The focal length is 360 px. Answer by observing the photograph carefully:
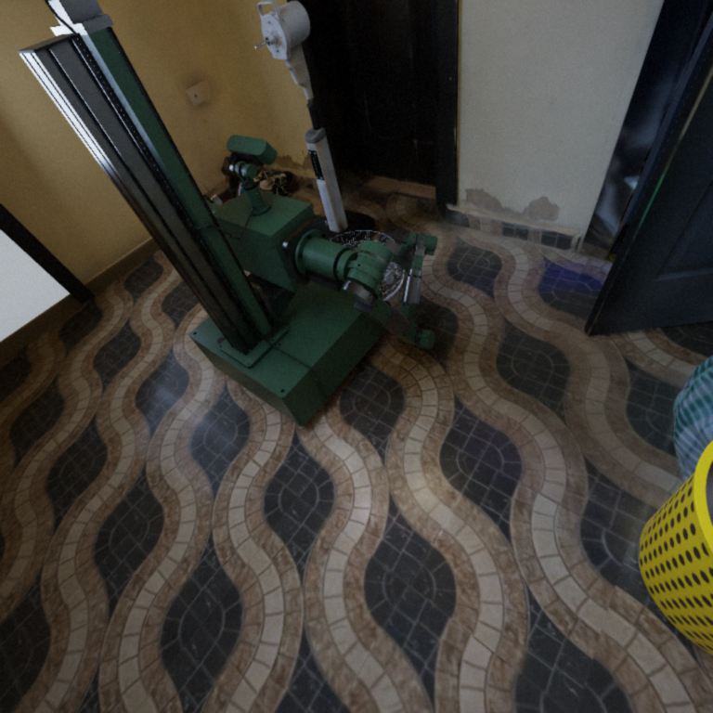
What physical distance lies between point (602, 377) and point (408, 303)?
26.79 inches

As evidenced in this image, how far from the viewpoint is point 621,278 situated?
1077 millimetres

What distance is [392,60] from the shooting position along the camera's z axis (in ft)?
5.537

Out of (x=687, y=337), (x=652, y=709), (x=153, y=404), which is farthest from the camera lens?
(x=153, y=404)

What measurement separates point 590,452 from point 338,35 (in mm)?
2060

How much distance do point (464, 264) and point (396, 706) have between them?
1510 millimetres

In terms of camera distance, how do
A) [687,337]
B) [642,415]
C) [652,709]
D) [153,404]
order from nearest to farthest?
[652,709]
[642,415]
[687,337]
[153,404]

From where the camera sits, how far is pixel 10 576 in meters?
1.163

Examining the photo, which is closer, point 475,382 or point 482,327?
point 475,382

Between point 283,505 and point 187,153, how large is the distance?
2.096 m

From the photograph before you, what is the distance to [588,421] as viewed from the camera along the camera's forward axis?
3.665ft

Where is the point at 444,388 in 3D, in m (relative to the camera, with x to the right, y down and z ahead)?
(0.308, 0.112, 1.280)

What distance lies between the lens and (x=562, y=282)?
147.0 centimetres

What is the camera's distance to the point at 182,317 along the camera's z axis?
1.797 meters

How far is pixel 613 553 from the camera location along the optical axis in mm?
908

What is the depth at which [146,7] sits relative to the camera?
1751 millimetres

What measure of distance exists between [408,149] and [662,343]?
1501 mm

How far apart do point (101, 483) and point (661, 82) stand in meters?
2.191

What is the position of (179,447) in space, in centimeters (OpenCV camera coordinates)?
(-64.9, 33.5, 133.8)

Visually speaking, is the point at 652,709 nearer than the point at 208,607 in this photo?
Yes

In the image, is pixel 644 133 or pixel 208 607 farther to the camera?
pixel 644 133

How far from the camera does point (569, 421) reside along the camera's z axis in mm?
1126

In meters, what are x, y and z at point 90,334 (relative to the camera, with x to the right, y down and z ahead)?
(-1.349, -0.111, 1.851)
